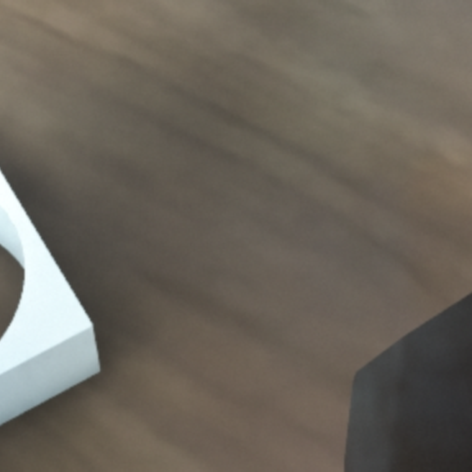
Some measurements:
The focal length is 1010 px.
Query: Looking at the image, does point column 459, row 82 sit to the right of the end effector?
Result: yes
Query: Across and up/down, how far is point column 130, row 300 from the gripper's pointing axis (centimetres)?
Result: left by 0.2 / down by 7.6
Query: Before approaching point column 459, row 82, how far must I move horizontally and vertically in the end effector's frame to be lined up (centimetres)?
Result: right by 9.7 / down by 3.2
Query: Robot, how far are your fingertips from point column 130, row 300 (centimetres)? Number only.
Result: 17.6
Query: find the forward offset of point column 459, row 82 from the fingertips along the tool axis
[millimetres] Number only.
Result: 215
